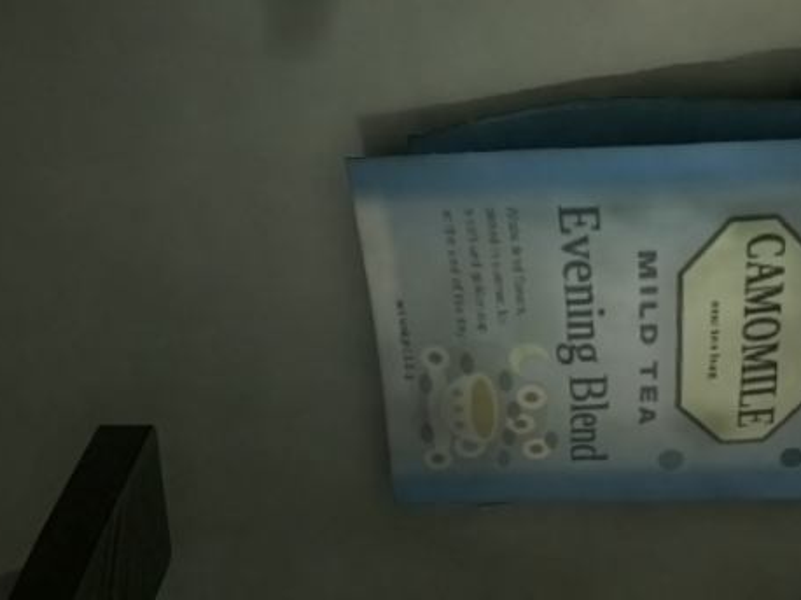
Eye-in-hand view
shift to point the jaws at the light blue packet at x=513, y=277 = 0 millimeters right and 11 millimeters up
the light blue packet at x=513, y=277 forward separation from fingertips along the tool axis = 25 millimeters
